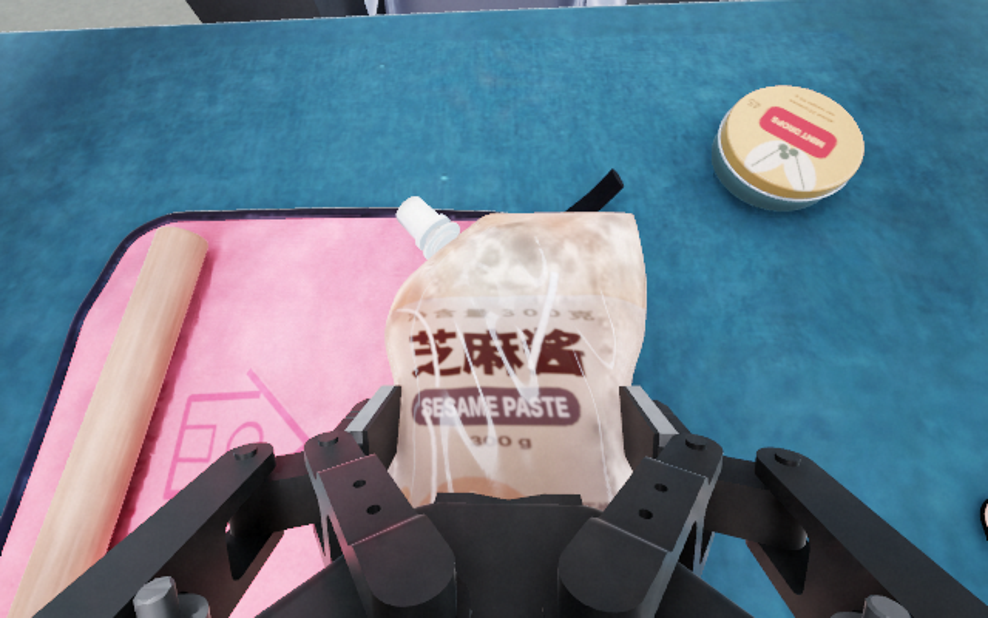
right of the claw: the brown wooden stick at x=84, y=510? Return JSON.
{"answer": false}

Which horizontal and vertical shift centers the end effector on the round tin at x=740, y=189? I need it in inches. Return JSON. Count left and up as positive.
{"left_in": -5.4, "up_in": 3.5}

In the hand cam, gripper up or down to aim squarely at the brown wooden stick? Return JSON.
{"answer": "down"}

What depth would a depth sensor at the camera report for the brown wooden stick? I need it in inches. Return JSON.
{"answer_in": 7.0}

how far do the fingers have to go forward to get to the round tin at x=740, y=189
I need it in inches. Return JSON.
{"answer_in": 4.3}

